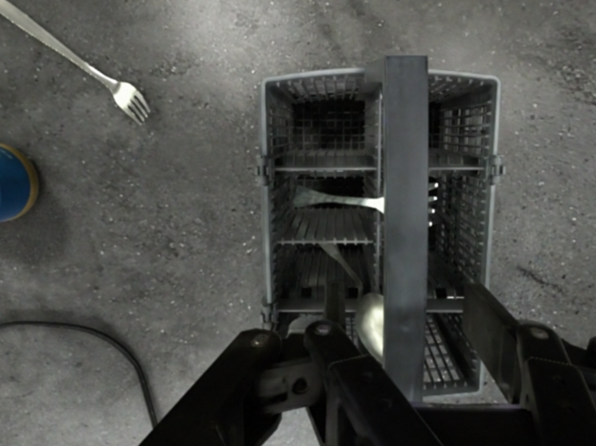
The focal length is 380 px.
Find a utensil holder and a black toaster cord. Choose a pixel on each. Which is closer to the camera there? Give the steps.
Utensil holder: at (417, 286), depth ≈ 14.6 cm
Black toaster cord: at (152, 418), depth ≈ 39.2 cm
Depths: 14.6 < 39.2
Closer to the camera: utensil holder
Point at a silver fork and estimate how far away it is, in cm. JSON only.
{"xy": [123, 88], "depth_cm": 34.6}
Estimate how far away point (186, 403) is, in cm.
8.3
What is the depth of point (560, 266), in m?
0.370
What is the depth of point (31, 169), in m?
0.354
